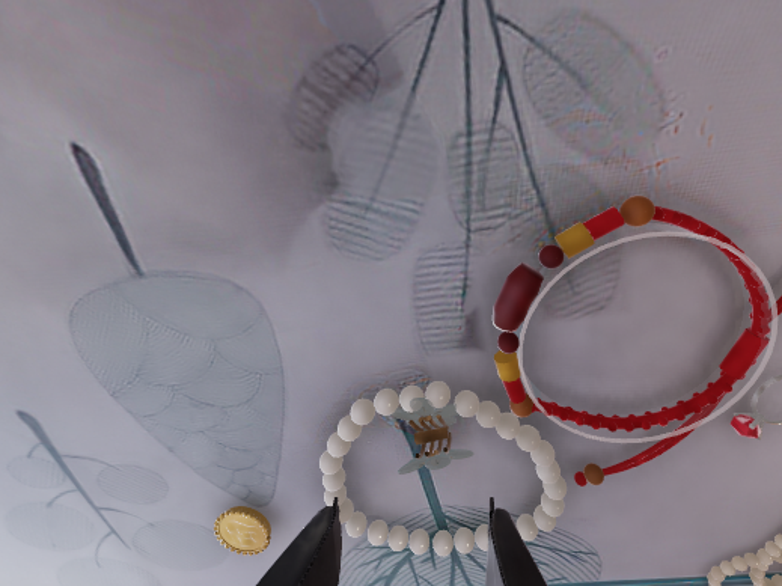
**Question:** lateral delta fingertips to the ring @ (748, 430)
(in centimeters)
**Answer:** Right by 9 centimeters.

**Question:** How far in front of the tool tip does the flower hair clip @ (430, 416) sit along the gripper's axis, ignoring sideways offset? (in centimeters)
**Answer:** About 2 centimeters.

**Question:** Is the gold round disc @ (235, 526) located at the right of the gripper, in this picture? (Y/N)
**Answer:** N.

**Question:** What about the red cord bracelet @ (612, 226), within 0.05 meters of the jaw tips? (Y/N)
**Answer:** N.

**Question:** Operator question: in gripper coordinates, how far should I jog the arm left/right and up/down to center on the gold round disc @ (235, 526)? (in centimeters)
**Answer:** Left by 6 centimeters, down by 4 centimeters.

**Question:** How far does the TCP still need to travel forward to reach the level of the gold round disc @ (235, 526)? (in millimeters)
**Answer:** About 31 millimeters.

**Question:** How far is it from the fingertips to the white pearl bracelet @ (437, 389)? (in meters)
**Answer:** About 0.03 meters.

